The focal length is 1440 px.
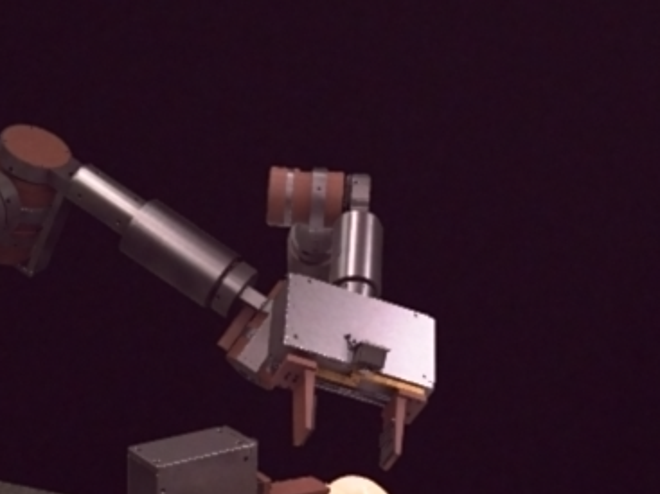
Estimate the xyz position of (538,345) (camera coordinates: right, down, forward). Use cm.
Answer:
(35.1, 16.7, 240.3)

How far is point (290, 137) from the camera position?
2371mm

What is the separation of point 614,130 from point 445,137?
0.265 metres

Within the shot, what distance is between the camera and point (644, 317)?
7.638ft

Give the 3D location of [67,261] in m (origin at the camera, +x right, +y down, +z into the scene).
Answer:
(-0.459, 0.026, 2.571)

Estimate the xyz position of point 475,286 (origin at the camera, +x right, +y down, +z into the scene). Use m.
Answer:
(0.241, 0.065, 2.374)

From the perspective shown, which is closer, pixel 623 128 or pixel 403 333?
pixel 403 333

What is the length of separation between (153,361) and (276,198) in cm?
125.7

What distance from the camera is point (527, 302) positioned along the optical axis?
2.372 m

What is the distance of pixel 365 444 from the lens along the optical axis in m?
2.552

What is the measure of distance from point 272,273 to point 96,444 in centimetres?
52.1

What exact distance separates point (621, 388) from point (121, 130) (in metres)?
0.941

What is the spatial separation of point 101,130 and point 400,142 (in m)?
0.509

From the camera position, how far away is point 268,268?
2480 mm

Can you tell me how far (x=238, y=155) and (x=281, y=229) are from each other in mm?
147

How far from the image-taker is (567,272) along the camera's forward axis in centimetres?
233.4

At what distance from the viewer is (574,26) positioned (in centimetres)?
216.1

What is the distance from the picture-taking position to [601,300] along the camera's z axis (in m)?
2.329

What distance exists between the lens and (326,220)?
4.594 feet
